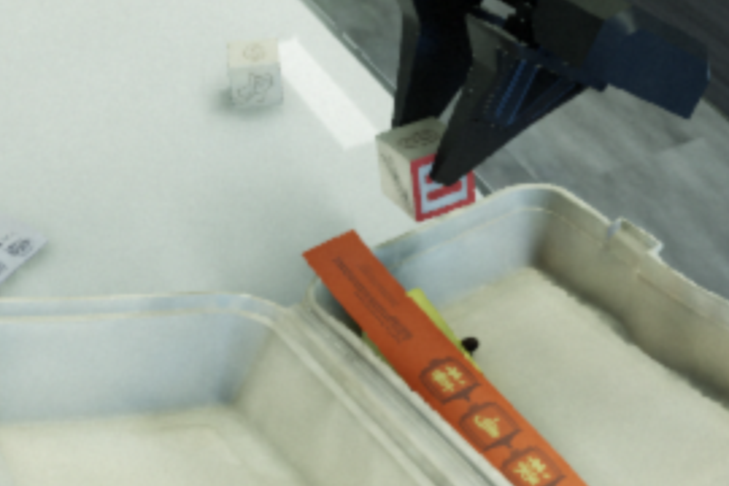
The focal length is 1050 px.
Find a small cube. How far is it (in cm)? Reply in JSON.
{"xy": [398, 149], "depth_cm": 42.7}
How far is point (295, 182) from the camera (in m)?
0.566
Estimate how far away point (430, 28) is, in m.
0.427
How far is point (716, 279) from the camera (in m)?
1.668
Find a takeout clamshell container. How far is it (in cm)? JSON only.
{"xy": [128, 481], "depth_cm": 39.5}
